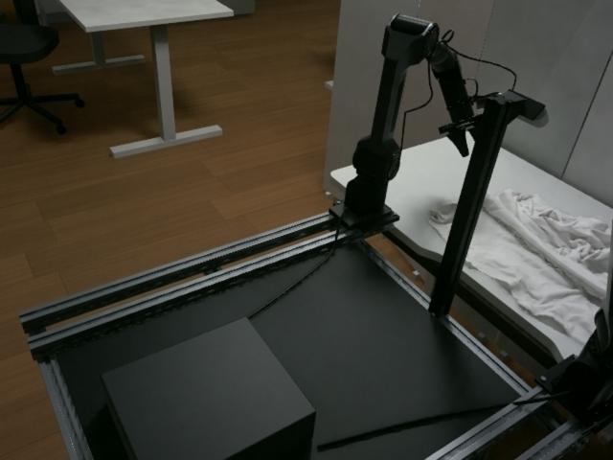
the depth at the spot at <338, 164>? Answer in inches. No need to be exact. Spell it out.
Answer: one hundred six inches
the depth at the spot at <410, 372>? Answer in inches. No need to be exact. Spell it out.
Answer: thirty-nine inches
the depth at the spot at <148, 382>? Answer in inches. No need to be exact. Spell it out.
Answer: thirty-four inches
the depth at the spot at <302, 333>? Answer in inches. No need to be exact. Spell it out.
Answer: forty-one inches
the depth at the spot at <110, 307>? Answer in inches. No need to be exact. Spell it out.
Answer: eighty-four inches
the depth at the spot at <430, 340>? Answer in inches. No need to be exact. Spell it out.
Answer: forty-two inches
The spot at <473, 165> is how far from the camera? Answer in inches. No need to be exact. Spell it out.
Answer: thirty-six inches
